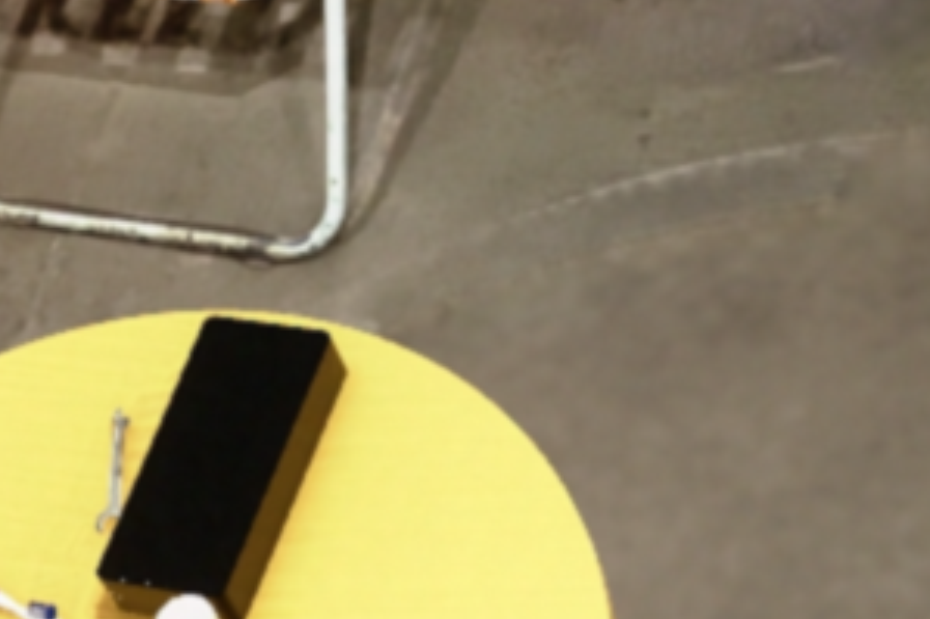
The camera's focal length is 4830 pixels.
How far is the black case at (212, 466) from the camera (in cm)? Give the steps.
Physical size ≈ 14.6 cm
Opposite edges: (151, 441), (295, 501)
Apparent size = √((295 − 151)² + (501 − 441)²) = 156 px
Depth = focal length × physical size / apparent size = 4830 × 14.6 / 156 = 452.0 cm
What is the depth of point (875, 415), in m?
5.25
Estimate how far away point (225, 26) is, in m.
5.88
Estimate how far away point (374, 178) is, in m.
5.67
